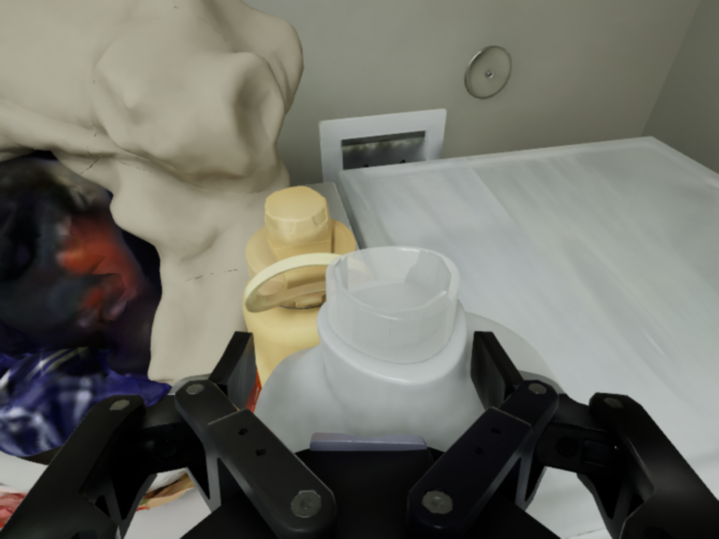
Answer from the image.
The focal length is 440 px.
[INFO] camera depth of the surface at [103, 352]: 13.2 inches
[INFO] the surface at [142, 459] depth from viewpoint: 4.8 inches
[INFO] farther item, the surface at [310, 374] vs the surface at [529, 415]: the surface at [310, 374]
